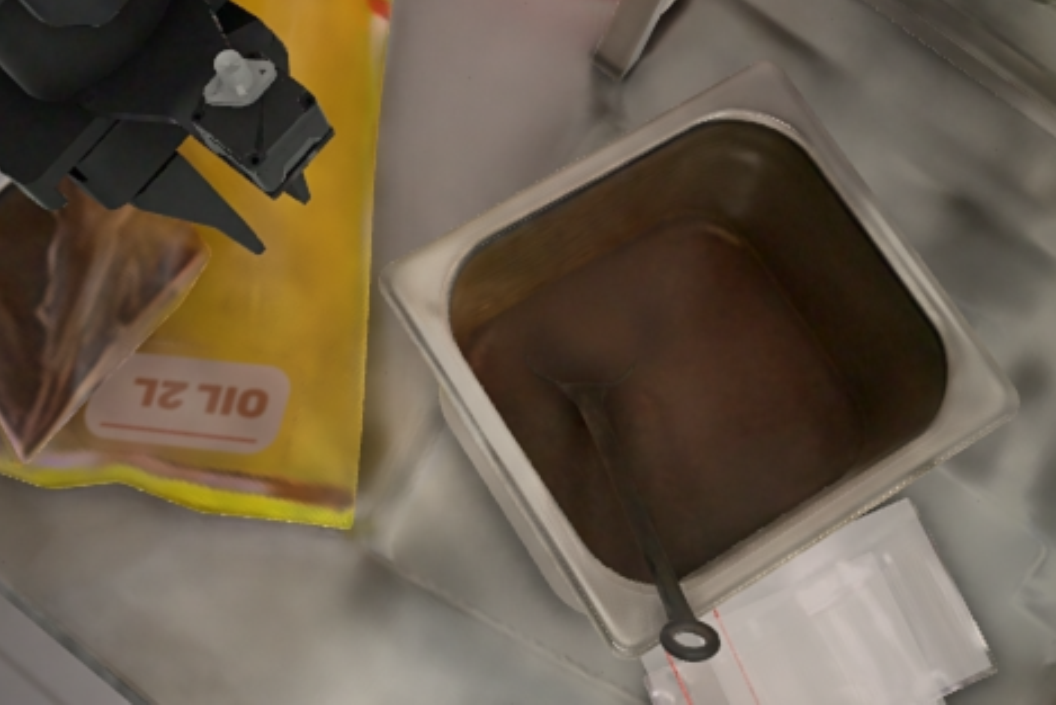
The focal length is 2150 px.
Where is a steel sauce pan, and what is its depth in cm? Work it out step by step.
Location: (744, 327)
Opposite edges: (484, 480), (892, 218)
Size in the image = √((892 - 484)² + (480 - 218)²) = 485 px
Physical size ≈ 17.7 cm
Distance = focal length · physical size / size in the image = 2150 · 17.7 / 485 = 78.5 cm
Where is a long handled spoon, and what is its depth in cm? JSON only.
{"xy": [584, 395], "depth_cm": 81.2}
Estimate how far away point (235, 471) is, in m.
0.787
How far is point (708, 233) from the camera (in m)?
0.847
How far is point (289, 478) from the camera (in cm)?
78.9
